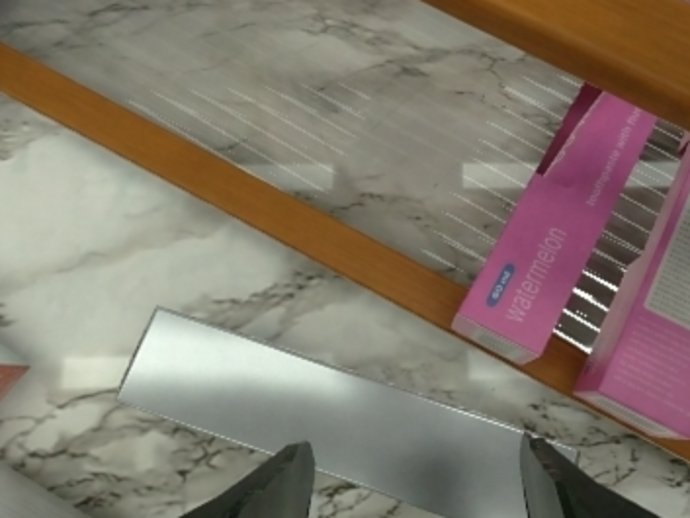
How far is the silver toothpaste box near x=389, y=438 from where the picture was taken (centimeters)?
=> 19.2
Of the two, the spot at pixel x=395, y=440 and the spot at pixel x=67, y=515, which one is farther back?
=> spot at pixel x=67, y=515
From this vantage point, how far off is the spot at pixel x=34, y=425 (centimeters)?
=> 25.9
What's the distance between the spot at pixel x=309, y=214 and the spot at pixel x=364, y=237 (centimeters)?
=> 2.6
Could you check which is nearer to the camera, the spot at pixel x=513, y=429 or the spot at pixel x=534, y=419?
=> spot at pixel x=513, y=429
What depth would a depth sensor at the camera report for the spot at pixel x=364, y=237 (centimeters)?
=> 23.3
